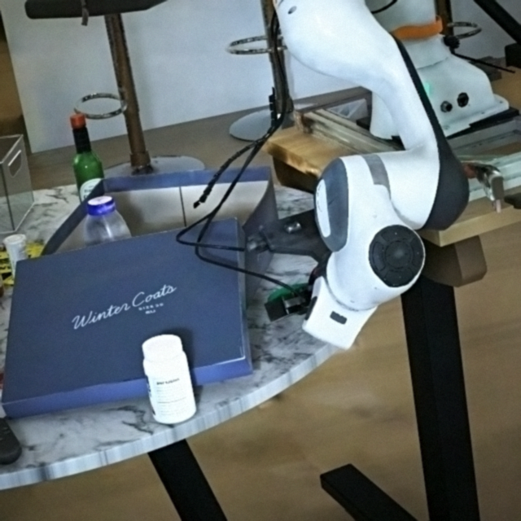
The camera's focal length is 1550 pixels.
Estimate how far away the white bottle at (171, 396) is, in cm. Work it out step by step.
Physical span ≈ 8.1 cm
Edge pixels: (164, 359), (176, 423)
Span in the image = √((176 - 164)² + (423 - 359)²) = 65 px
Depth = focal length × physical span / span in the image = 1550 × 8.1 / 65 = 193.2 cm
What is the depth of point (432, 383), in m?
2.573
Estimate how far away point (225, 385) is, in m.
1.923
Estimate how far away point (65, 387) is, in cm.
190.3
